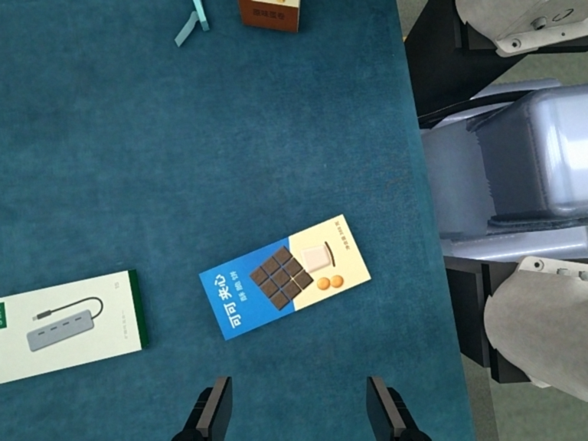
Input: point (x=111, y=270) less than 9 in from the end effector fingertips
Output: no
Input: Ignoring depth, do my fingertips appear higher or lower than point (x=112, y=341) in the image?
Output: lower
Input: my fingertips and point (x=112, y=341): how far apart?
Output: 35.2 cm
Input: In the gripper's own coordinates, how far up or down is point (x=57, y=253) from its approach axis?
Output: up: 2.5 cm
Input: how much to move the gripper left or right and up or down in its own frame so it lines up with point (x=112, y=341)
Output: left: 25.3 cm, then down: 9.1 cm
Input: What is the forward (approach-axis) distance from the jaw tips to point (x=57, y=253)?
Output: 26.6 cm
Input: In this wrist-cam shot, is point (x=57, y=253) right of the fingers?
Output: no
